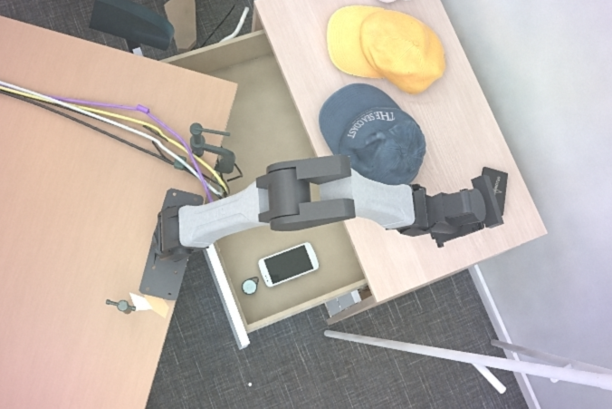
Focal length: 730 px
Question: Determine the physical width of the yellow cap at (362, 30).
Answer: 0.15 meters

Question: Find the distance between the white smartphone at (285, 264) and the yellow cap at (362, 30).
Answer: 0.53 meters

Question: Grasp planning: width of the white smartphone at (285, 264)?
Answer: 0.07 meters

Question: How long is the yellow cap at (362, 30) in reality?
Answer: 0.27 meters

